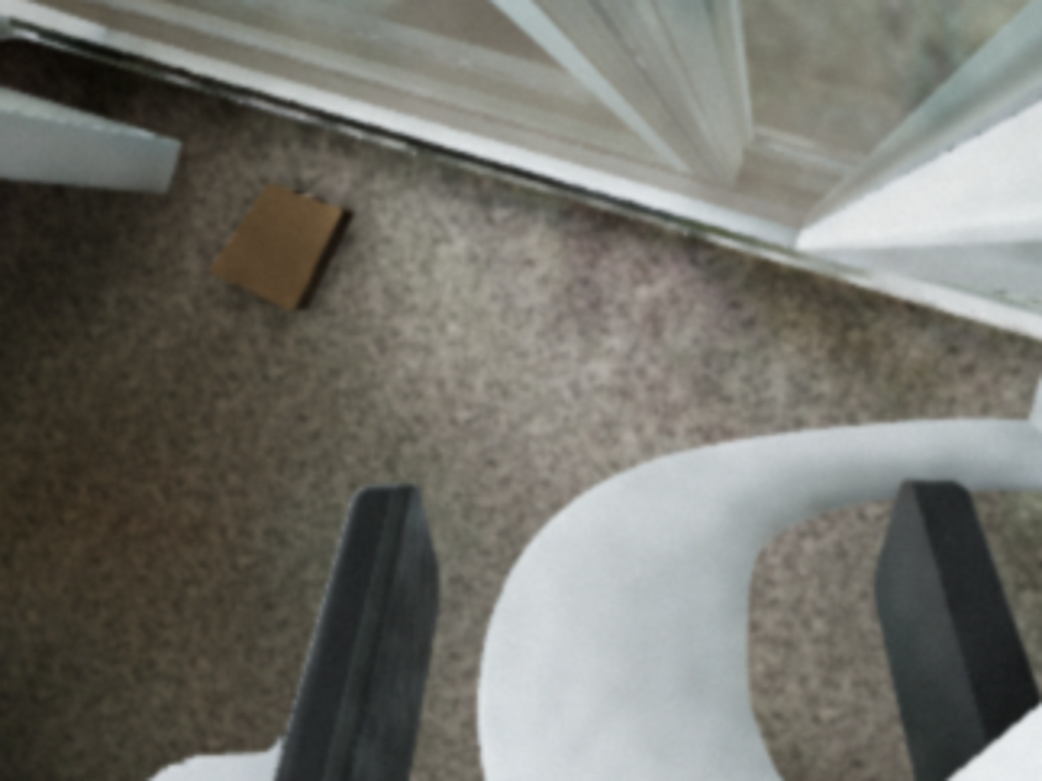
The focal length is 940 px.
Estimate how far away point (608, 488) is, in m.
0.10
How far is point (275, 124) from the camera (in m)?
1.14
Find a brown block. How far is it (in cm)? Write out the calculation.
Location: (298, 259)
Endpoints: (257, 293), (305, 194)
Apparent size = sqrt((305 - 257)^2 + (293 - 194)^2) = 110 px
Real size: about 13.4 cm
Distance from the camera = focal length * real size / apparent size = 940 * 13.4 / 110 = 114.5 cm
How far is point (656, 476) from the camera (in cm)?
10.7
